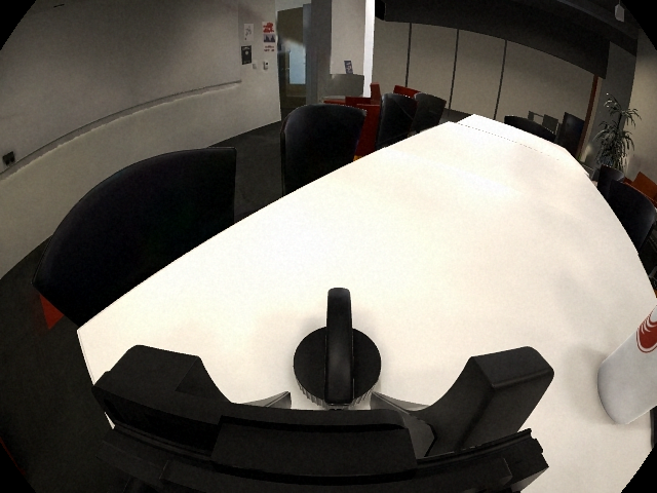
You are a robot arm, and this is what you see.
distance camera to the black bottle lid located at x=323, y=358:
0.191 m
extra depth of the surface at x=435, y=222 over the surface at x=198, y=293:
0.115 m
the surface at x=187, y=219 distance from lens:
0.526 m
